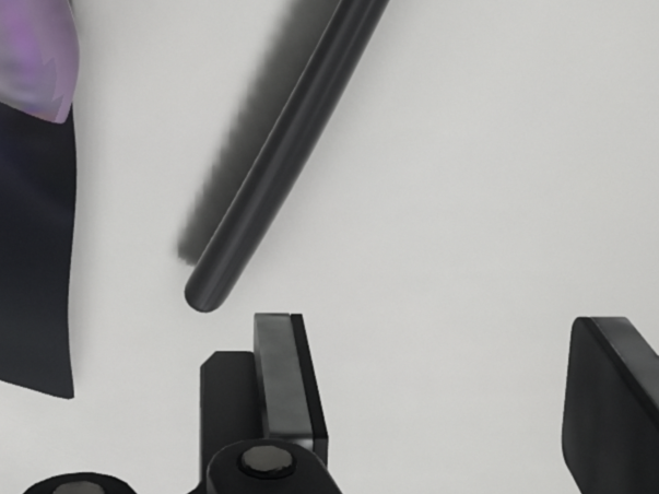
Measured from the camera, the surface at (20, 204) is 32.3cm away.
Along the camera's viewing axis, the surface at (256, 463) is 12.0cm out.
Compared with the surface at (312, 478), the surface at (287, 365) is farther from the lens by 2.7cm.
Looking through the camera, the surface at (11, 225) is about 33.0cm away.
